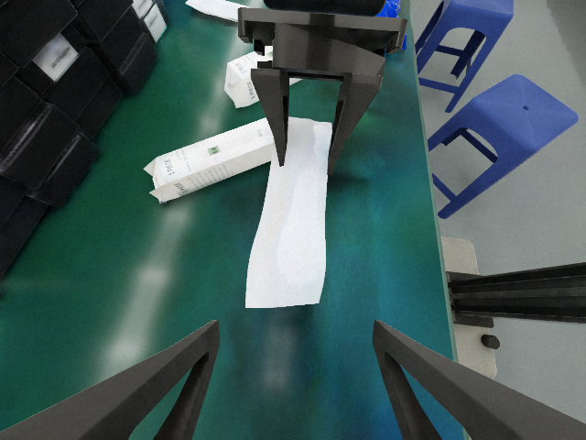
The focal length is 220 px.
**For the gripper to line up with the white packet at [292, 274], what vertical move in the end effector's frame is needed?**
Up 0.5 in.

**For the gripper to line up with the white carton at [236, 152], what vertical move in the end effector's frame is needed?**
Up 3.9 in.

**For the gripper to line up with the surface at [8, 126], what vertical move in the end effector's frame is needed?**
Up 4.9 in.

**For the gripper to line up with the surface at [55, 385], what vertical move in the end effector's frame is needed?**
Down 5.1 in.

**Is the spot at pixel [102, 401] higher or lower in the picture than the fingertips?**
Lower.

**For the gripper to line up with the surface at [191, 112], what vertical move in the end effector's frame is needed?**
Up 6.5 in.

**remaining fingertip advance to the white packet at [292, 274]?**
1.5 in.

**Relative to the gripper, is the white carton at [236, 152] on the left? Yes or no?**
Yes.

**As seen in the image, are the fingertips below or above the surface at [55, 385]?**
Above.

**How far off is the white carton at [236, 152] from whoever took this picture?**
10.6 in.

